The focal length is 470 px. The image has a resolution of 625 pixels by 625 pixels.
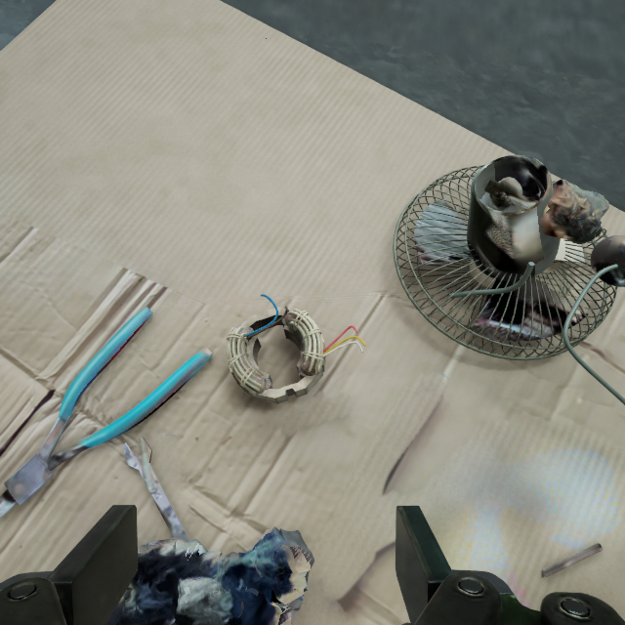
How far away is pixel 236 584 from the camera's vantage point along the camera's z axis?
1.254 feet

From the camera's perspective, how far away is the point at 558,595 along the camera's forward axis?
0.312ft

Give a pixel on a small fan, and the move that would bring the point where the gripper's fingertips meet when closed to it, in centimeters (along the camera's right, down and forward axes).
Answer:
(511, 204), offset (19.4, -16.4, 27.8)

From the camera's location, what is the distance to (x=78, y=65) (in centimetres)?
63.3

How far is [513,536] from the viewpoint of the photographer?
0.46m

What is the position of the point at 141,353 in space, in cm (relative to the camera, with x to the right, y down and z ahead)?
(-18.4, 4.3, 51.0)

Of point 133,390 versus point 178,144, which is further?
point 178,144

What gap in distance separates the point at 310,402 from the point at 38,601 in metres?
0.41

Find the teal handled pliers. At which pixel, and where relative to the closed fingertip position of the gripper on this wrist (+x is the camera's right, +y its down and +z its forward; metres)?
[18, 481], offset (-0.269, 0.096, 0.303)

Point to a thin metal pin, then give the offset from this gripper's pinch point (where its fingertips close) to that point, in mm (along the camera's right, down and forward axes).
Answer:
(590, 549), offset (281, 161, 305)

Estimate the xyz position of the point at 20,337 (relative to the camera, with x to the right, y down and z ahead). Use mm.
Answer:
(-314, 27, 510)

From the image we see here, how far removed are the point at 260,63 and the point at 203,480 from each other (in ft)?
1.75

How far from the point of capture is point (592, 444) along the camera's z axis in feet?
1.62

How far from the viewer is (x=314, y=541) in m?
0.46

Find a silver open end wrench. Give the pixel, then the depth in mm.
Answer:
(137,460), 469 mm

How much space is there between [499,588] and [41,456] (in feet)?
1.57

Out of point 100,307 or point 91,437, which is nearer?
point 91,437

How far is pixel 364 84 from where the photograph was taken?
639 millimetres

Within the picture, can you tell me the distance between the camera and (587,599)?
9.4 cm

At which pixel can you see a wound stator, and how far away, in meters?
[311,368], 0.453 meters

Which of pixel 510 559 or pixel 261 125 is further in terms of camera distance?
pixel 261 125

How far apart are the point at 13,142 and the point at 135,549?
620 millimetres
